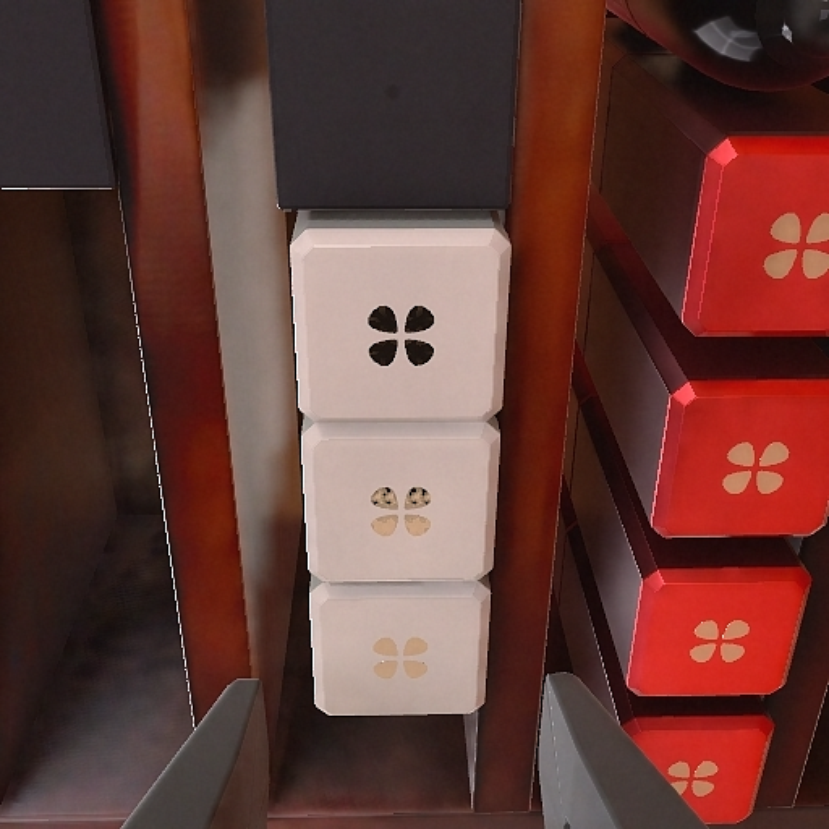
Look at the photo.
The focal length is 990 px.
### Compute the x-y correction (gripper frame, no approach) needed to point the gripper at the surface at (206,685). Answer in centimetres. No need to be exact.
It's 3 centimetres left and 1 centimetre down.

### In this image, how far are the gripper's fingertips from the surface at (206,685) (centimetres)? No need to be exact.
approx 3 centimetres

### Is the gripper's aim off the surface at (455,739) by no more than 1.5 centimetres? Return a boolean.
false

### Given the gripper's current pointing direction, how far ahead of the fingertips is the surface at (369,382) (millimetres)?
Close to 12 millimetres.

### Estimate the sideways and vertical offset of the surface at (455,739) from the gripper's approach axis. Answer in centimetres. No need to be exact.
It's 1 centimetre right and 4 centimetres down.

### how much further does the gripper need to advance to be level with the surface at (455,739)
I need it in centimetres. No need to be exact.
The surface at (455,739) is 3 centimetres ahead.

